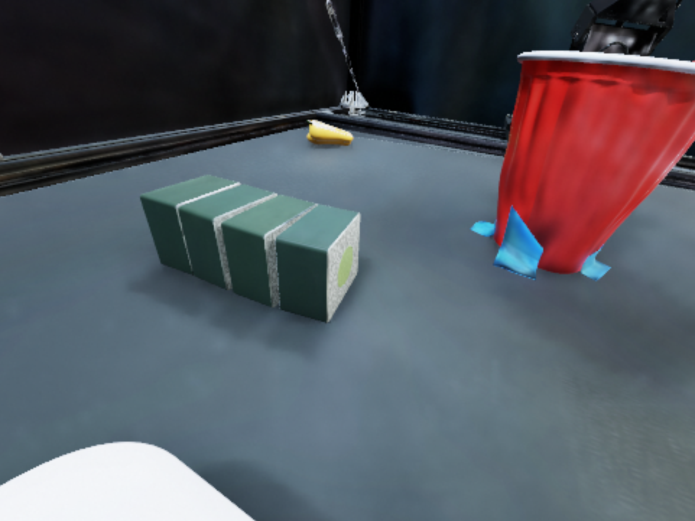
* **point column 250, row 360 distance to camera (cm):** 12
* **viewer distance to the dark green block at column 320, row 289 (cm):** 12
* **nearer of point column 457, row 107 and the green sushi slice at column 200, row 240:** green sushi slice at column 200, row 240
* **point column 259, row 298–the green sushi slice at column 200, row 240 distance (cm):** 4
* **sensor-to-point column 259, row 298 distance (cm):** 14
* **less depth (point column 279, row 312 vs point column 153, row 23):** point column 279, row 312
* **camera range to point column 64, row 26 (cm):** 23
